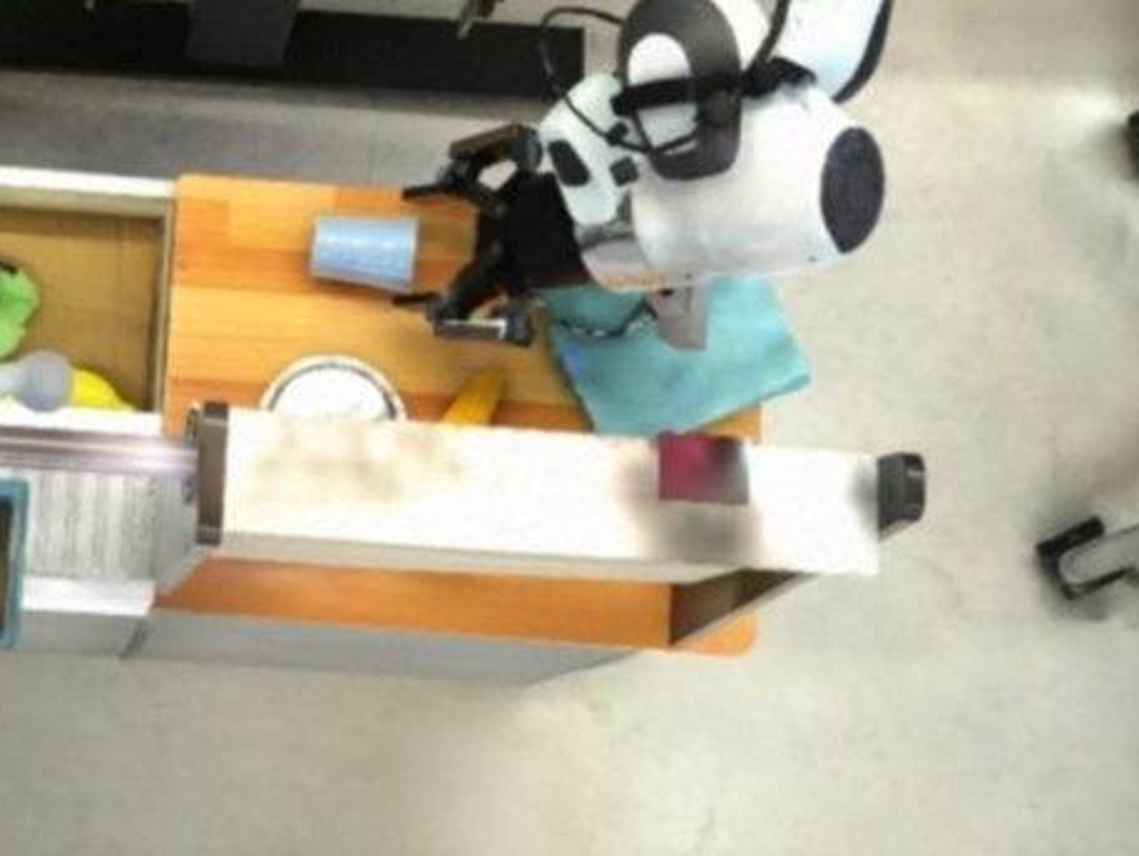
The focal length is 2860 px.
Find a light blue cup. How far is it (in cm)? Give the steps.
Position in the image: (332, 252)
Endpoints: (313, 247), (415, 256)
Apparent size = √((415 - 313)² + (256 - 247)²) = 102 px
Physical size ≈ 6.6 cm
Distance from the camera = focal length · physical size / apparent size = 2860 · 6.6 / 102 = 185.1 cm
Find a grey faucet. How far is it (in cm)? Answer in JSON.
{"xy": [48, 381], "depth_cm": 170.0}
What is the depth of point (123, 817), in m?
2.359
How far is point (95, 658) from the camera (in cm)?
238.7
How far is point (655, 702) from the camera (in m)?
2.409
